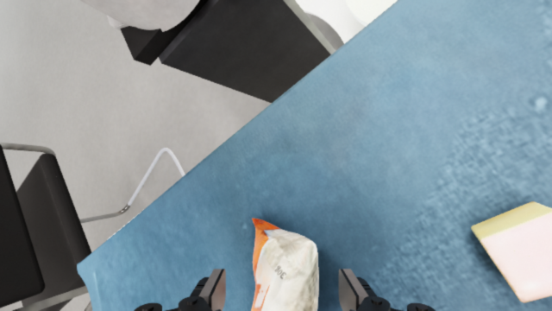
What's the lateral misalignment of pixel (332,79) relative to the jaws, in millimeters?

41 mm to the right.

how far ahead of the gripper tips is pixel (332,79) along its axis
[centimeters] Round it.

4 cm.

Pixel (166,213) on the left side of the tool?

Yes

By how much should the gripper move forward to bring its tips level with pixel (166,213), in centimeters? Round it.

Pixel (166,213): 13 cm.

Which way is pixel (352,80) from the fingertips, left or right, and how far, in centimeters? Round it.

5 cm to the right, approximately.

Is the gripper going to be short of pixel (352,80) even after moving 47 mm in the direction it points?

No

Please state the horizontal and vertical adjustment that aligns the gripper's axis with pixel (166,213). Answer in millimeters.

You'd move 125 mm to the left and 17 mm up.

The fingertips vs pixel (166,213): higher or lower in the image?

In the image, the fingertips appear lower than pixel (166,213).

